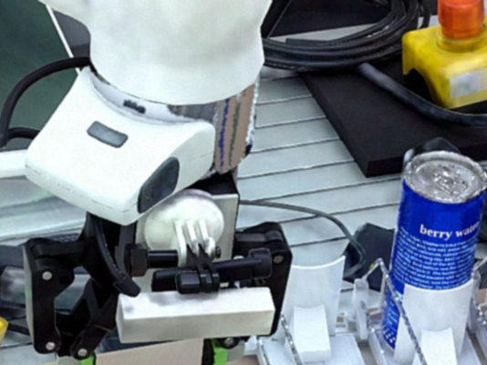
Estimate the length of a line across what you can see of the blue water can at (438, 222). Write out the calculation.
Physical span ≈ 8.8 cm
Opposite edges: (428, 289), (449, 151)
Span in pixels = sqrt((449 - 428)^2 + (289 - 151)^2) = 140 px
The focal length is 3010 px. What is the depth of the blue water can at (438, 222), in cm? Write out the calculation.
Distance = focal length * physical span / span in pixels = 3010 * 8.8 / 140 = 189.2 cm
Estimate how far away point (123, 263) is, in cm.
154.8
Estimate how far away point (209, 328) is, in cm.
149.1
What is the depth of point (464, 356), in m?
1.95
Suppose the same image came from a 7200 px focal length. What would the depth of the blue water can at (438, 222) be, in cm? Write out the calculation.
Distance = focal length * physical span / span in pixels = 7200 * 8.8 / 140 = 452.6 cm
